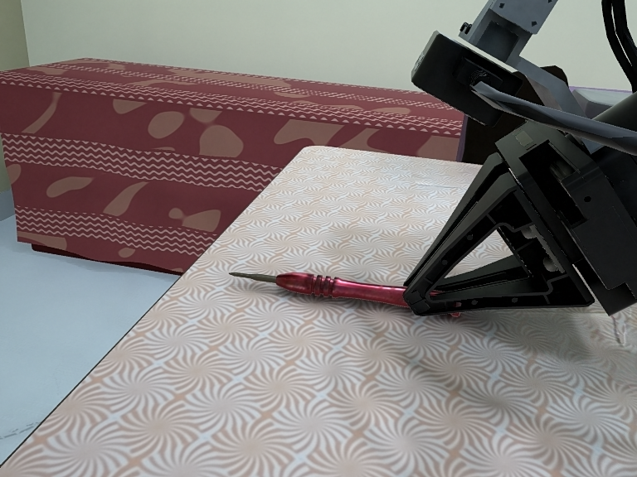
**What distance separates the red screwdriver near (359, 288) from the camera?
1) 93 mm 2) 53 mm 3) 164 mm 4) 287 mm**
4

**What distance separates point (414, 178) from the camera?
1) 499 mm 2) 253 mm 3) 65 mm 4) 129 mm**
1

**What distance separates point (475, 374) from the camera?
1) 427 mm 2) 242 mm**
2

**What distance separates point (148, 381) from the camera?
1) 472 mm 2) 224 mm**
2

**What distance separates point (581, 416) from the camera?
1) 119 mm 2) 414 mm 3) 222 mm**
3

